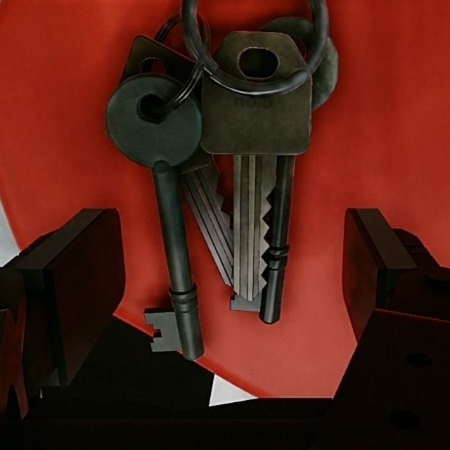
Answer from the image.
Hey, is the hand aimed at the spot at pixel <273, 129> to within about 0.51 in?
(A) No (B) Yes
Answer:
(A)
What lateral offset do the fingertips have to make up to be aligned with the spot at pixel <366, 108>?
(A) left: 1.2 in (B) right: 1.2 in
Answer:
(B)
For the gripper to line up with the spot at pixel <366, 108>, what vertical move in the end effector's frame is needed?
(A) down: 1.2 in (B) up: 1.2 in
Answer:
(B)
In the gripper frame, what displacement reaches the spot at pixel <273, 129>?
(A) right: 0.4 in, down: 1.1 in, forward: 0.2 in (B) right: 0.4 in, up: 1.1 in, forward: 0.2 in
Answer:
(B)
